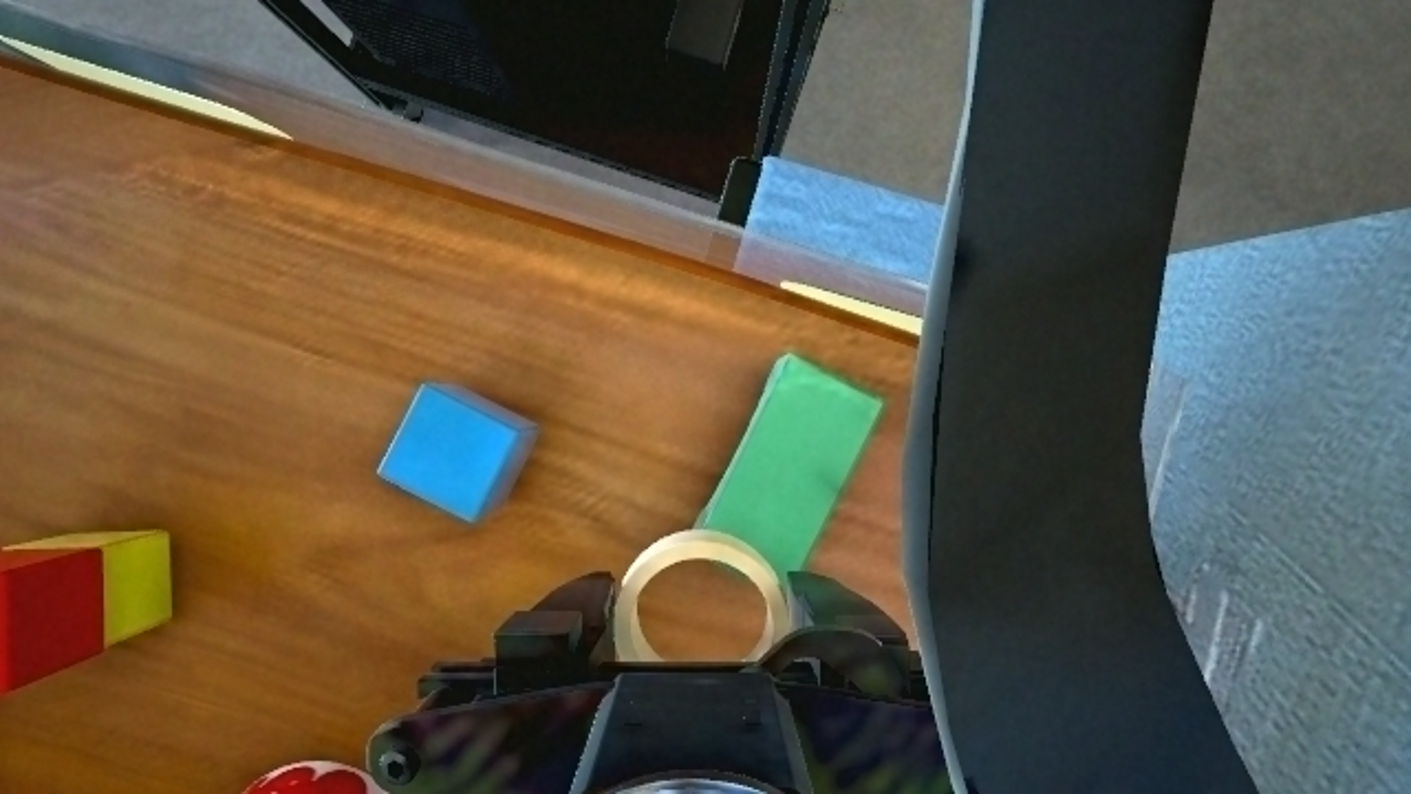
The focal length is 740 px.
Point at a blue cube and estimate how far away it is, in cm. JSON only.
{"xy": [464, 437], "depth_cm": 20.2}
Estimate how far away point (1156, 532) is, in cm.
39.2
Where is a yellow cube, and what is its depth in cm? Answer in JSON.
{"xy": [131, 596], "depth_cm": 21.4}
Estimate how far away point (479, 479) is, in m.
0.20
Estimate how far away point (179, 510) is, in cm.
23.1
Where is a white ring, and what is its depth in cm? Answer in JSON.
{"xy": [666, 554], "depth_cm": 16.9}
